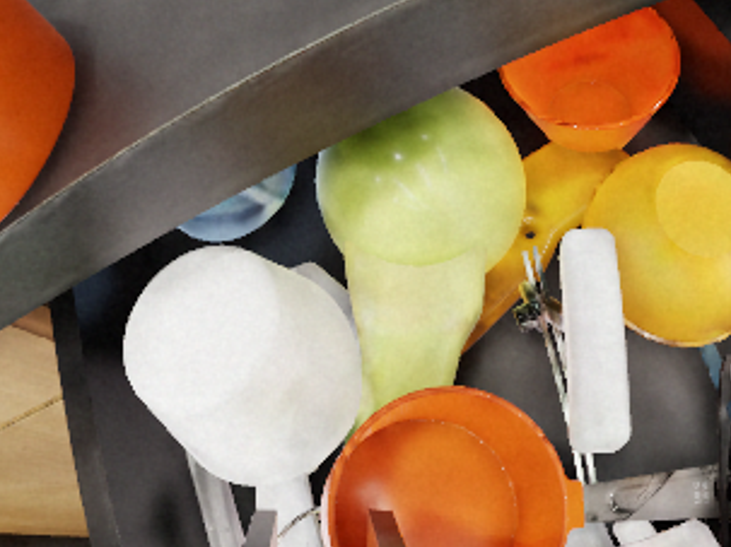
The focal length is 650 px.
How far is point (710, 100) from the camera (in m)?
0.200
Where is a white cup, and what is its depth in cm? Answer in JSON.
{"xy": [203, 324], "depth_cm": 21.0}
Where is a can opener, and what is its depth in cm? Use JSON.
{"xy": [609, 432], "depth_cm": 17.7}
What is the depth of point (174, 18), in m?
0.162
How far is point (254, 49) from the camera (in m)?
0.147
